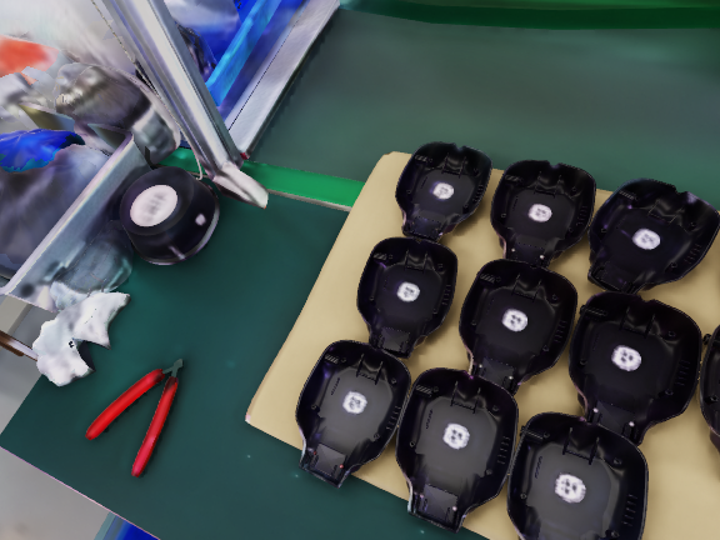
Could you work out the distance between the blue plastic bag @ [30, 151] and the metal post @ [171, 73]?
254 mm

Judge whether the metal post @ [171, 73] lies more than 1000 mm away from the camera. (Y/N)
N

More than 300 mm between the camera and the ear cup @ [514, 319]? (Y/N)
Y

What is the distance between the ear cup @ [514, 319] and the spot at pixel [439, 261], measured point to point?
92 mm

How far do you reckon the spot at pixel [536, 166] is from the spot at pixel [179, 68]?
393 mm

Tell me which of the spot at pixel [439, 261] and the blue plastic bag @ [30, 151] sits nearer to the lens.
The spot at pixel [439, 261]

Say the depth of the spot at pixel [400, 113].
664 mm

need distance the spot at pixel [354, 348] to the spot at pixel [363, 471]
111 mm

